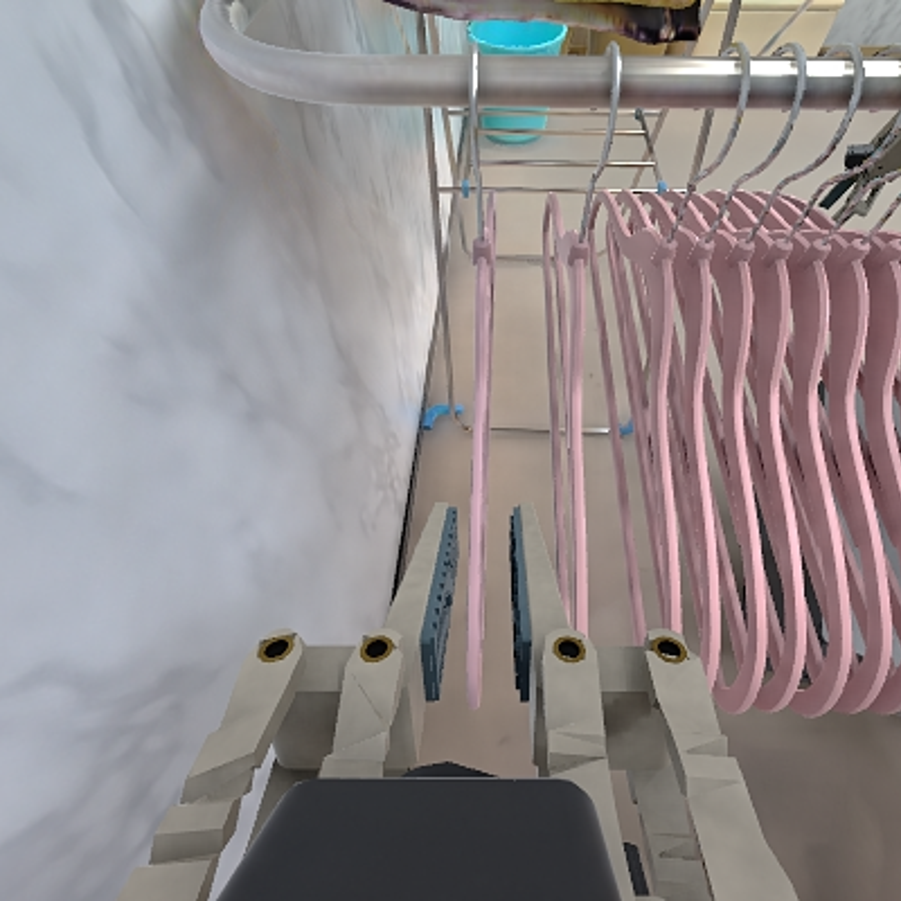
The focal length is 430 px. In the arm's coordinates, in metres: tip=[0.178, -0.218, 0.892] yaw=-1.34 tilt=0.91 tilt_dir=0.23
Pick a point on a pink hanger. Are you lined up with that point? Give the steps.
Pink hanger: at (476, 525)
Where the gripper would land if lowered straight down: (496, 664)
Gap right in the picture ≈ -0.006 m
Gap up in the picture ≈ 0.025 m
Picture right, in the arm's axes = (cos(yaw), sin(yaw)) = (cos(-1.34), sin(-1.34)) = (0.229, -0.973)
Picture up, in the arm's axes = (-sin(yaw), cos(yaw)) = (0.973, 0.229)
Move = gap right · picture right + gap up · picture up = -0.006 · (0.229, -0.973) + 0.025 · (0.973, 0.229) = (0.023, 0.012) m
Goal = tip + move = (0.178, -0.218) + (0.023, 0.012) = (0.201, -0.206) m
Length of the move = √(0.023² + 0.012²) = 0.026 m
Lined up (within 0.02 m)? 0.026 ≥ 0.02, so no
